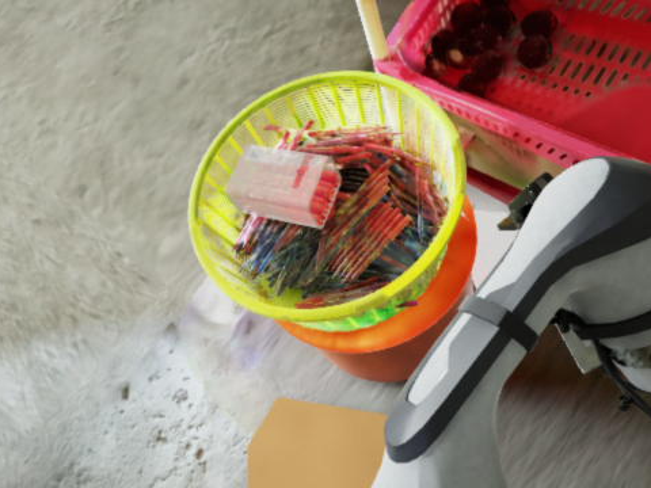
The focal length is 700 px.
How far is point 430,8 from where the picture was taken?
1.238 meters

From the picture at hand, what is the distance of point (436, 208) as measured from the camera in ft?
3.558

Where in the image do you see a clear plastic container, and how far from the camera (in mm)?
(289,182), 1048 mm

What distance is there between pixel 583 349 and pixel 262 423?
2.726ft

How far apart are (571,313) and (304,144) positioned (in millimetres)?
687

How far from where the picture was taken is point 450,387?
0.442 metres

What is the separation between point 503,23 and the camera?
123.1 centimetres

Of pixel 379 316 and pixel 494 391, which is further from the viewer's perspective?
pixel 379 316

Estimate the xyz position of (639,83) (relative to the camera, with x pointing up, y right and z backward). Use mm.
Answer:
(257, 502, -1148)

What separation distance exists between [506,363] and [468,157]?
0.961 m

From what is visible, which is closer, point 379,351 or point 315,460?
point 379,351

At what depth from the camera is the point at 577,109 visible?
1158mm

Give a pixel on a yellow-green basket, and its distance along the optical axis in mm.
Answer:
(285, 302), 1128 mm

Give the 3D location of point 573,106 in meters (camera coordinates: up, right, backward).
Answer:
(0.224, 0.402, -1.162)

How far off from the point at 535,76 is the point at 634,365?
81.7 cm

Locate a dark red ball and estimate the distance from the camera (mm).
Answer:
[490, 58], 1186 mm

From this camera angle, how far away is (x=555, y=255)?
451 mm

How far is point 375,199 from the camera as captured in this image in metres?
1.082

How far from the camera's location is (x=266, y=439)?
1.312 m

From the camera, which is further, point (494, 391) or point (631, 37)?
point (631, 37)
